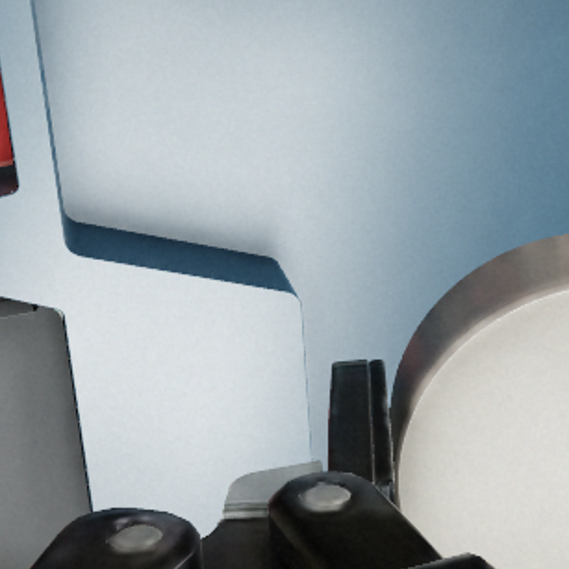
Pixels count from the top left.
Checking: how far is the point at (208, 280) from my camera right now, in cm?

roughly 35.2 centimeters

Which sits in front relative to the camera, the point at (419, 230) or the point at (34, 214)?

the point at (34, 214)

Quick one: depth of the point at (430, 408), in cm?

roughly 14.8 centimeters

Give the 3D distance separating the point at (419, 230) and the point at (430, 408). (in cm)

roughly 25.3 centimeters

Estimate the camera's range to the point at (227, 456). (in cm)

roughly 37.0 centimeters

